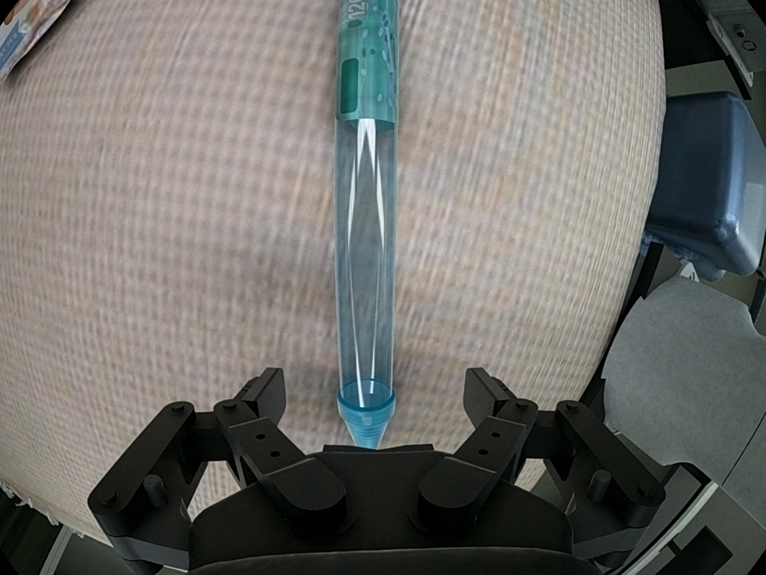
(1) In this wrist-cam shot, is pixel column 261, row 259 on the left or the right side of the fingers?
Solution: Left.
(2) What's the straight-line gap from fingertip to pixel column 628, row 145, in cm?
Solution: 24.0 cm.
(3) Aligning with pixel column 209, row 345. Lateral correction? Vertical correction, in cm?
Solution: Left 9.5 cm, then up 1.1 cm.
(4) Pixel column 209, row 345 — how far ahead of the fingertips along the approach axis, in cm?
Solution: 1.9 cm.
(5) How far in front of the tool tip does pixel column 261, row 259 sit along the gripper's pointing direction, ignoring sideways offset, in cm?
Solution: 1.6 cm.
